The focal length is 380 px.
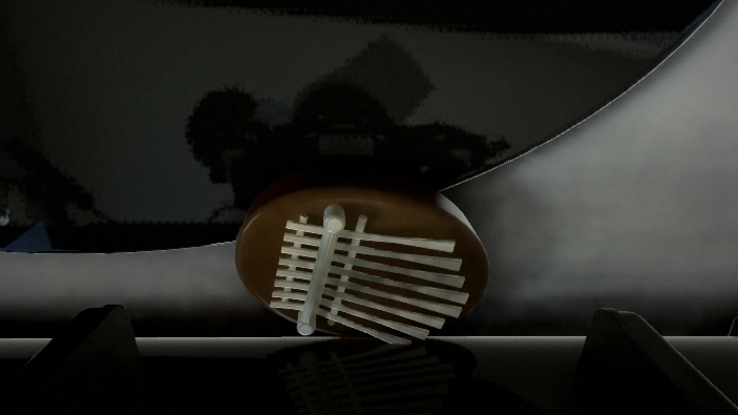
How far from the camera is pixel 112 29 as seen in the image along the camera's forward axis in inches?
3.50

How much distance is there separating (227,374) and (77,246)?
0.063m

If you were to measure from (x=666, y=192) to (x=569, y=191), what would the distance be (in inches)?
1.18

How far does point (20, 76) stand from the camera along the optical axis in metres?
0.092

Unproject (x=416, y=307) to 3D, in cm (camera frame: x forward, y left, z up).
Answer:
(10.8, -1.3, -2.8)

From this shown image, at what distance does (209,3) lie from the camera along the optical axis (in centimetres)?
8.8

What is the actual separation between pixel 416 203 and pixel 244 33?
0.059 metres

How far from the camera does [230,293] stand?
126 mm

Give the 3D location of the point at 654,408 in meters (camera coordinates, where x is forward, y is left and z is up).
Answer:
(0.056, -0.042, -0.029)

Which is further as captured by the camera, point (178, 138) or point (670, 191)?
point (670, 191)

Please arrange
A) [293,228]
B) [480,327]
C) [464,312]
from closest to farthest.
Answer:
[293,228], [464,312], [480,327]

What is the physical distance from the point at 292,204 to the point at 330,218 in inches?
0.44

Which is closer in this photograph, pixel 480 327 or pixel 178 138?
pixel 178 138

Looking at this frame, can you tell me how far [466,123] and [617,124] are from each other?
48mm

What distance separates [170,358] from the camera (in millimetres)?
98

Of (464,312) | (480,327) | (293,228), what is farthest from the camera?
(480,327)

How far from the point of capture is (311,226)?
0.296 ft

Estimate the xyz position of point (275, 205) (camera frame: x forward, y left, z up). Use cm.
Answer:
(9.0, 2.3, 0.0)

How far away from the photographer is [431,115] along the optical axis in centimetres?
10.1

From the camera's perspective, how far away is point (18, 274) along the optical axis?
0.122m

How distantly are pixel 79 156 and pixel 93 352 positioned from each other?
0.065 m

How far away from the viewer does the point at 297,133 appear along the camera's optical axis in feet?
0.330

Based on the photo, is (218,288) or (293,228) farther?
(218,288)
